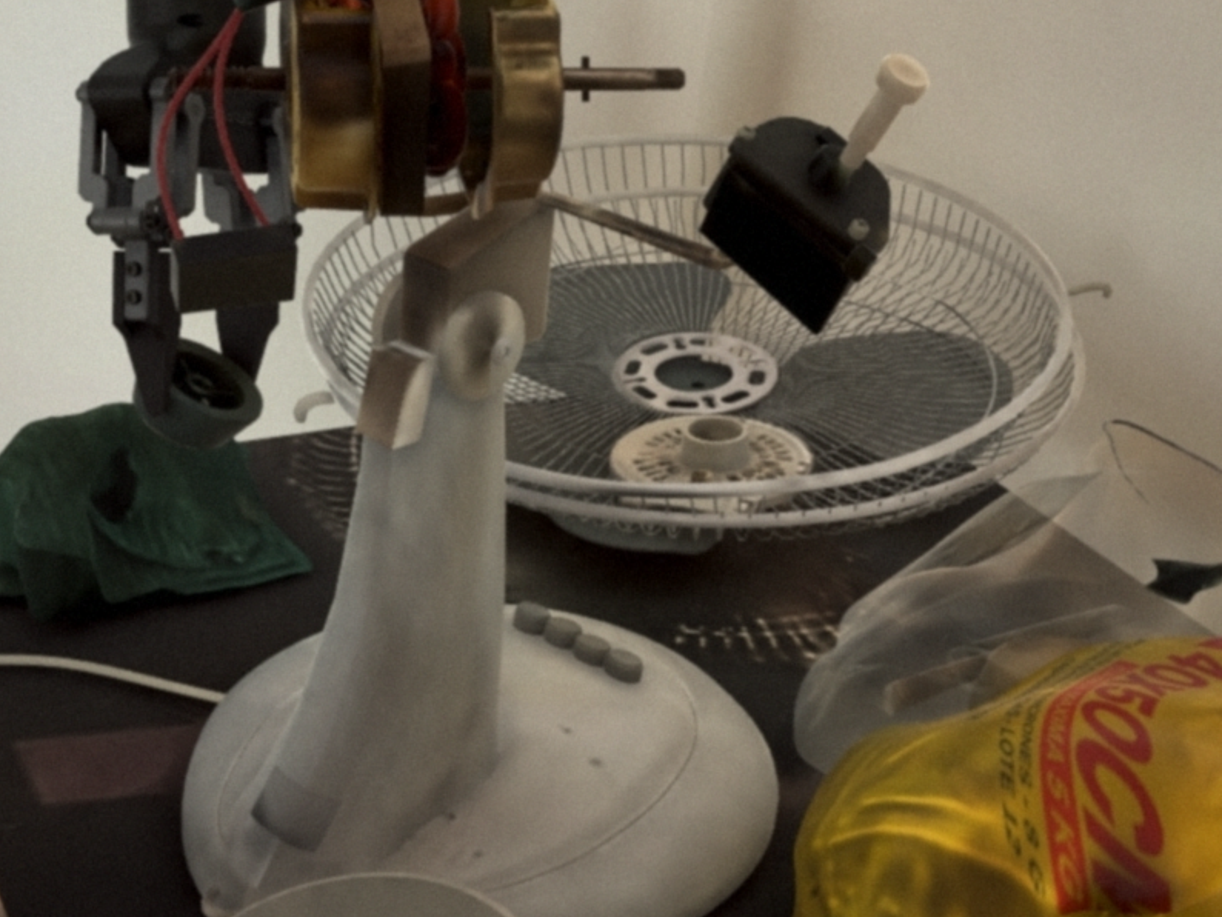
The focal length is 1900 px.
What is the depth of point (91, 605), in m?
0.863
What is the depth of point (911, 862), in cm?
68.9
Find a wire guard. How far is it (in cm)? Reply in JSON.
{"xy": [562, 503], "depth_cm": 87.4}
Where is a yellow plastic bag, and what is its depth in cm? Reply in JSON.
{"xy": [1115, 820], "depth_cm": 68.7}
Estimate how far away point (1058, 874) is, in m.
0.689
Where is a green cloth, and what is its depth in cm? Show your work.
Location: (160, 523)
Endpoints: (94, 408), (131, 598)
Size in pixels = √((131 − 94)² + (598 − 408)²) = 194 px
Physical size ≈ 9.0 cm
Distance from the camera = focal length × physical size / size in pixels = 1900 × 9.0 / 194 = 88.1 cm
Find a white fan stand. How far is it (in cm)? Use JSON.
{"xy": [448, 762], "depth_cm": 70.0}
